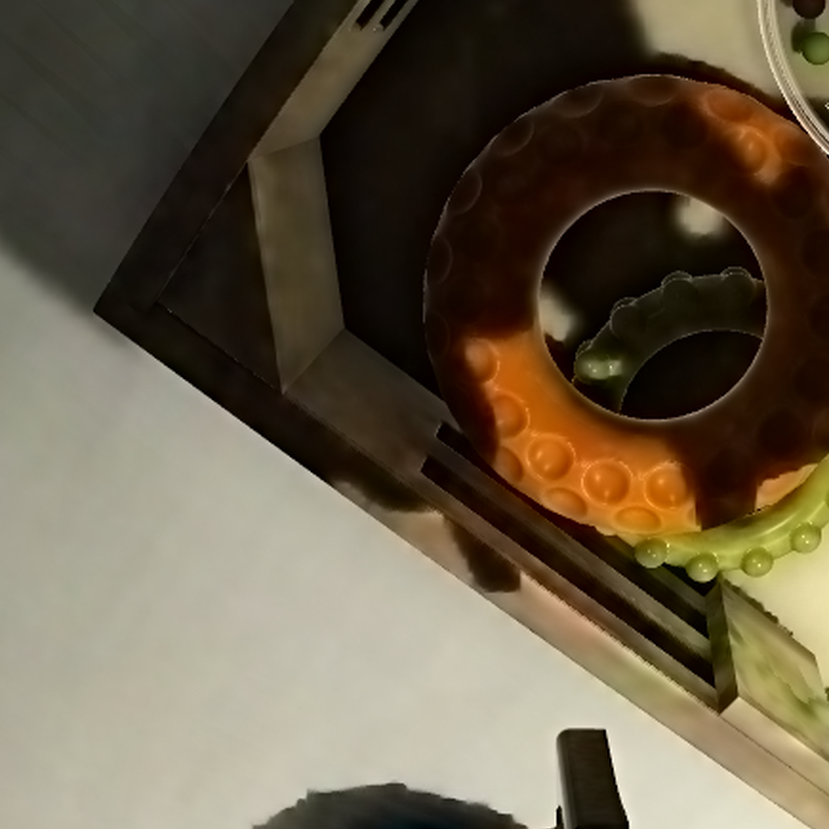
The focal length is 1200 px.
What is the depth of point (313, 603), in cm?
28.4
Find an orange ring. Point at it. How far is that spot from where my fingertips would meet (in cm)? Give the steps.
Where the fingertips would meet: pixel (738, 774), depth ≈ 16.8 cm
Orange ring: pixel (572, 469), depth ≈ 22.5 cm
Forward = object depth - fingertip depth = 22.5 - 16.8 = 5.7 cm
Right of the fingertips ≈ -2.1 cm
Down from the fingertips ≈ -4.6 cm
Distance = √(forward² + right² + down²) = √(5.7² + (-2.1)² + (-4.6)²) = 7.6 cm
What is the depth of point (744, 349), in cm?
24.9
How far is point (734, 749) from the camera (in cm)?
22.8
